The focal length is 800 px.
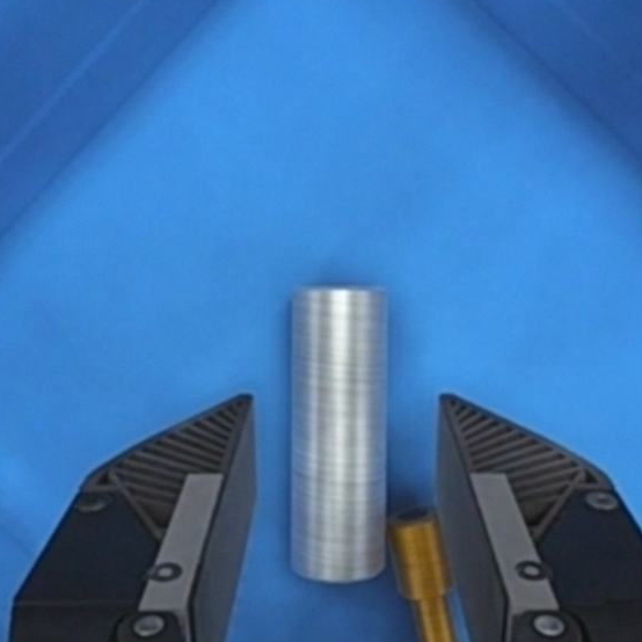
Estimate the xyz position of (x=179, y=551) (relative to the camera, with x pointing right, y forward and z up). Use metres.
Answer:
(-0.021, 0.118, -0.034)

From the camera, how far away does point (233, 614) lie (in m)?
0.219

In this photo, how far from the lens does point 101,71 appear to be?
0.195 meters

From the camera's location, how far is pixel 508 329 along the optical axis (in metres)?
0.214

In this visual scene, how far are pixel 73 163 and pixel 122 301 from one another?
39mm

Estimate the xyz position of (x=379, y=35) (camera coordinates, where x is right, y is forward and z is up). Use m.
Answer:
(0.016, 0.212, 0.076)

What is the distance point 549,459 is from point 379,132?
0.104 m

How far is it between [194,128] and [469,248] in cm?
8.1

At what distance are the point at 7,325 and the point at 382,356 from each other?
0.103m

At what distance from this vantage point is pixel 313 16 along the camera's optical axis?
212 mm

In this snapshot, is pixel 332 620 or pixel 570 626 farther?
pixel 332 620

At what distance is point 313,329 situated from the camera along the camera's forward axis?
0.192 metres

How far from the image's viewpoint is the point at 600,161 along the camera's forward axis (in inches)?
8.33

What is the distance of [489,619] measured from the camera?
0.118 metres

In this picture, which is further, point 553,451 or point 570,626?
point 553,451

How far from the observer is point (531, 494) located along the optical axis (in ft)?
0.437

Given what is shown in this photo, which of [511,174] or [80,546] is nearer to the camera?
[80,546]
